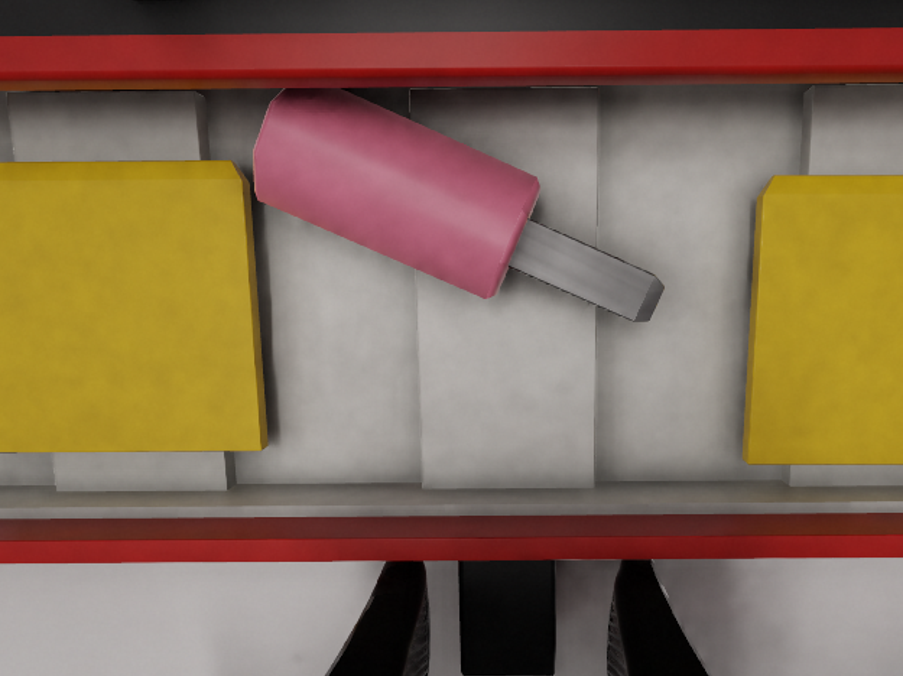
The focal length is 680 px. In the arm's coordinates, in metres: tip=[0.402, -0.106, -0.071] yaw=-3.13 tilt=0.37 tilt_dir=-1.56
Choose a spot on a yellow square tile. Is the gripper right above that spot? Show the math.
Yellow square tile: pixel (116, 353)
Where the gripper would land: (518, 575)
Offset right in the picture ≈ -0.071 m
Offset up in the picture ≈ 0.041 m
Picture right, in the arm's axes = (cos(yaw), sin(yaw)) = (cos(-3.13), sin(-3.13)) = (-1.000, -0.012)
Picture up, in the arm's axes = (-sin(yaw), cos(yaw)) = (0.012, -1.000)
Move = offset right · picture right + offset up · picture up = -0.071 · (-1.000, -0.012) + 0.041 · (0.012, -1.000) = (0.071, -0.040) m
New position = tip + move = (0.402, -0.106) + (0.071, -0.040) = (0.473, -0.146) m
Length of the move = √(0.071² + (-0.040)²) = 0.081 m
Lined up (within 0.02 m)? 0.081 ≥ 0.02, so no
